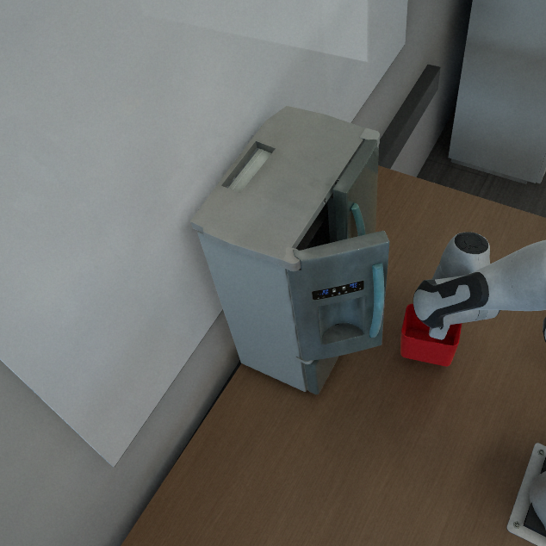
**Question:** how far away is the grey toy fridge at pixel [271, 244] from the camera in this shot
**Answer:** 109 cm.

**Question:** Estimate the distance between the camera and the surface at [163, 90].
**Answer:** 100 cm.

**Question:** Say the depth of the surface at [328, 430].
**Answer:** 146 cm.

**Question:** What's the depth to the surface at [310, 382]?
**Answer:** 144 cm.

**Question:** is the surface at [395, 145] further away than 490 cm from cam
(Y/N)
**Answer:** N.

